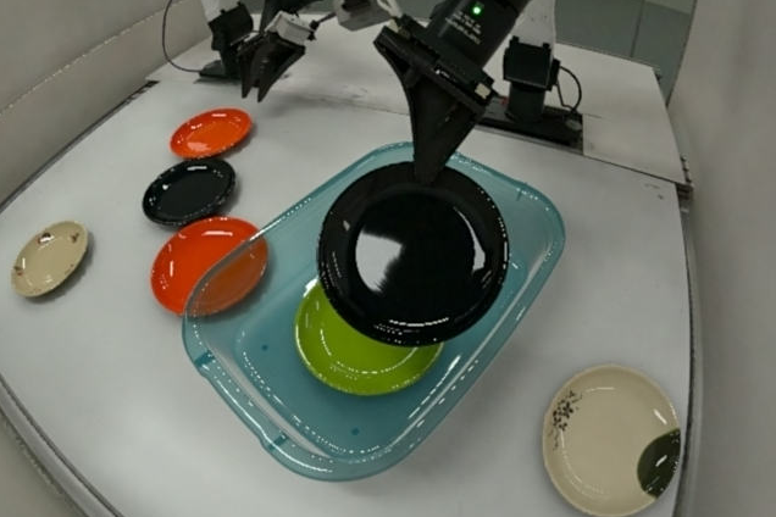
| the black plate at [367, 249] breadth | 15.0 cm |
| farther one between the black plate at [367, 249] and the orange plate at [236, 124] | the orange plate |
